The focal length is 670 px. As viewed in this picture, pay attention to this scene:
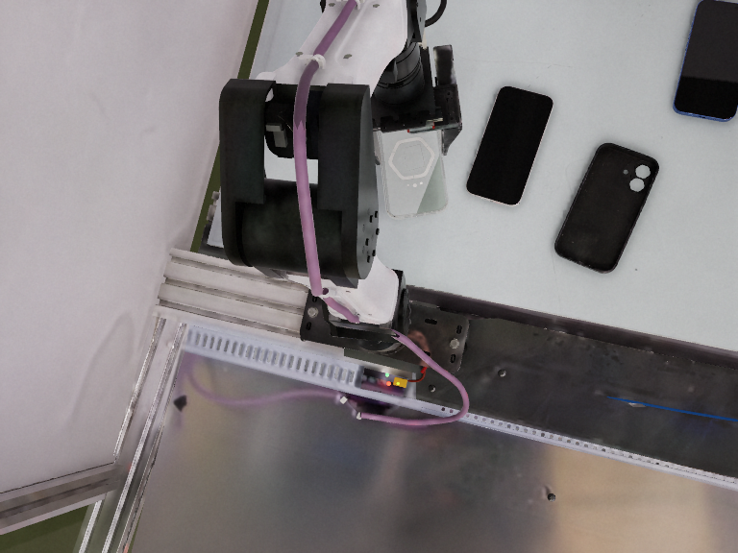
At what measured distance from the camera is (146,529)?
0.853m

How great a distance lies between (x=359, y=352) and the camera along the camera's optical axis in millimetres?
835

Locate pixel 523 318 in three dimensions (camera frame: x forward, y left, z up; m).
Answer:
(0.826, -0.190, -0.052)

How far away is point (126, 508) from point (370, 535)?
1.047ft

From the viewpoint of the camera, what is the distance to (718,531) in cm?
74.2

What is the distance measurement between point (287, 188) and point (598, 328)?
0.514 metres

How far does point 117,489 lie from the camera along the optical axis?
86.6cm

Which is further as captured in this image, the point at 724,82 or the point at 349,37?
the point at 724,82

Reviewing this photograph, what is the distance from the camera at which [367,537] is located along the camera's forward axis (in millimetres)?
806

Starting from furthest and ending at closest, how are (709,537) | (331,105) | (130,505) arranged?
(130,505)
(709,537)
(331,105)

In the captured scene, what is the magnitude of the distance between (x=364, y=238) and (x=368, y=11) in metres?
0.187

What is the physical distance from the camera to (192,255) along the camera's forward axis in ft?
2.929

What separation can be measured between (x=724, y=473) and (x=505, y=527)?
0.820 feet

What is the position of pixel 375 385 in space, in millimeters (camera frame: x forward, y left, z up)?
(827, -8, -135)

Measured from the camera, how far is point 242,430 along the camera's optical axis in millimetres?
849

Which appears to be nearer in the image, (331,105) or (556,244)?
(331,105)

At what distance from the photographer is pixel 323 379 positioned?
0.838 meters
